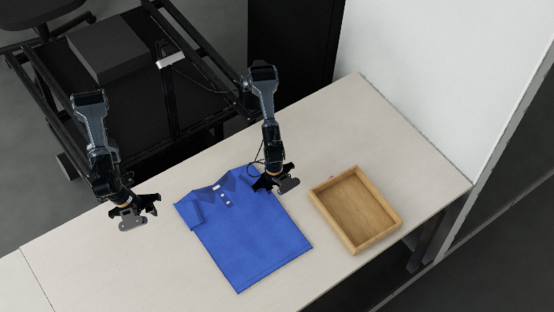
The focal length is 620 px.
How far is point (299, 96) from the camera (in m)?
3.067
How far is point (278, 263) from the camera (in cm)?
204.6
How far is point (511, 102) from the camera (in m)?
1.997
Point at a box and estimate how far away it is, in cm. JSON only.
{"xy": [343, 203], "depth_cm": 221.7}
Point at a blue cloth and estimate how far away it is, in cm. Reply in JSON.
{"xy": [241, 227], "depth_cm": 210.9}
